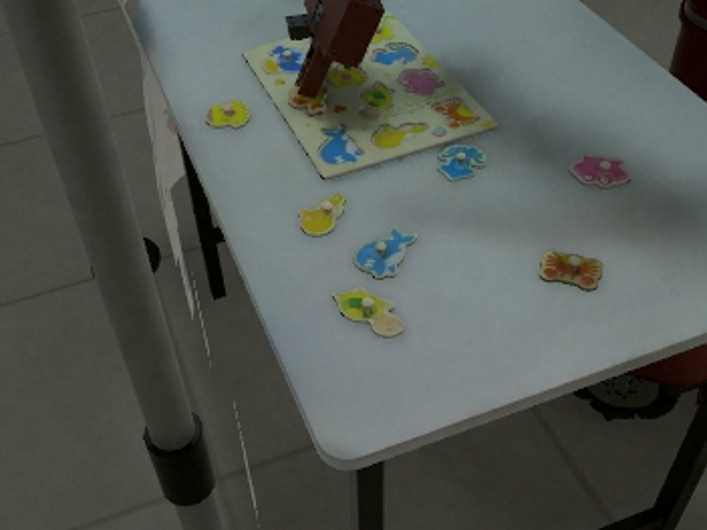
Distance of pixel (329, 11) from the lens in inches? Tell me briefly.
Somewhere near 37.7 inches.
Give the depth of the cream ocean puzzle board at (383, 121) relative to the camera. Measure in inches. Tell me briefly.
40.4 inches, roughly.
Would you say pixel (695, 452) is behind pixel (683, 361), depth-wise, from the camera's view? Return a boolean.
False
What depth would a depth sensor at the camera report for pixel (474, 111) in inches? Tell me briefly.
About 40.7 inches.
Order pixel (95, 250) and pixel (232, 107) by distance to the camera: which is closest? Tell me briefly.
That would be pixel (95, 250).
